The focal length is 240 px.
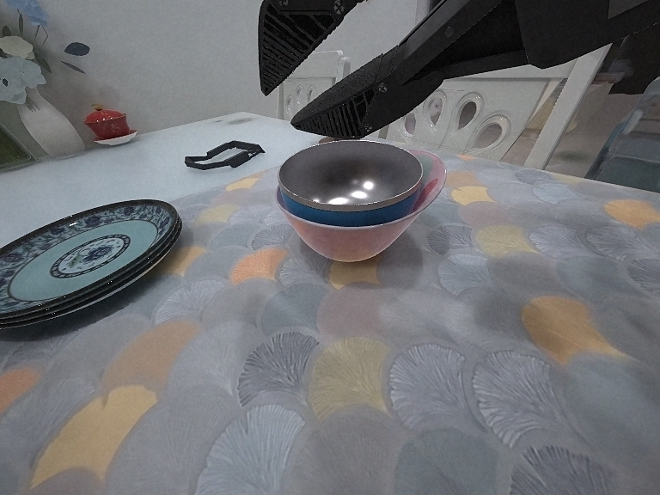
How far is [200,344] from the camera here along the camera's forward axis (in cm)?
17.7

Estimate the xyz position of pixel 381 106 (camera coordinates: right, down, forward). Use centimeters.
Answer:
(2.9, -7.8, 13.2)

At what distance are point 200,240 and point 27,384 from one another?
0.17m

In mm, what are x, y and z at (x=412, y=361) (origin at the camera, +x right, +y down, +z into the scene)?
(53, 73, 153)

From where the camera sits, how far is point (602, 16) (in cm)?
7.5

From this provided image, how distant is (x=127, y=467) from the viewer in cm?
12.5

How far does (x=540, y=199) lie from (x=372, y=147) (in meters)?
0.21

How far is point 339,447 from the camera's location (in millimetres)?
124

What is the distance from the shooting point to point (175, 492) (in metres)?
0.12

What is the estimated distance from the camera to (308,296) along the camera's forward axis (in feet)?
0.66

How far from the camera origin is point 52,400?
0.509ft

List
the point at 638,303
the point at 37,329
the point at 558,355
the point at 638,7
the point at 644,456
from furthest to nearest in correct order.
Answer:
the point at 37,329, the point at 638,303, the point at 558,355, the point at 644,456, the point at 638,7

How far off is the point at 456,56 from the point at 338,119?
0.07 meters

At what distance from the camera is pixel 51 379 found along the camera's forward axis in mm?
167

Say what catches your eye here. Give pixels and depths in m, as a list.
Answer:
- white vase [61,136]: 0.646 m
- pink bowl [431,185]: 0.197 m
- red container [105,115]: 0.674 m
- blue floral plate [76,255]: 0.254 m

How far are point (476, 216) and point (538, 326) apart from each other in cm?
14.0

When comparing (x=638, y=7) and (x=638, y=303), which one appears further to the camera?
(x=638, y=303)

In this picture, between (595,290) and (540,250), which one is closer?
(595,290)
